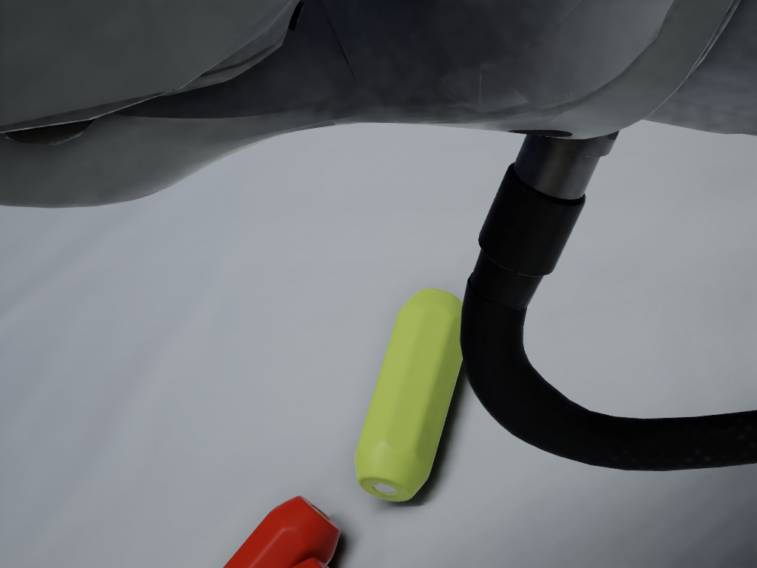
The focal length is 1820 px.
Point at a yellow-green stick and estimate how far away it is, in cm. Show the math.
Location: (417, 397)
Opposite edges: (382, 499), (442, 289)
Size in the image = √((442 − 382)² + (499 − 289)²) = 218 px
Physical size ≈ 5.3 cm
Depth = focal length × physical size / size in the image = 1820 × 5.3 / 218 = 44.2 cm
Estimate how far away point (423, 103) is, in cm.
20.0
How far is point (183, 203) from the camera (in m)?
0.57
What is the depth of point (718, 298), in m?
0.41
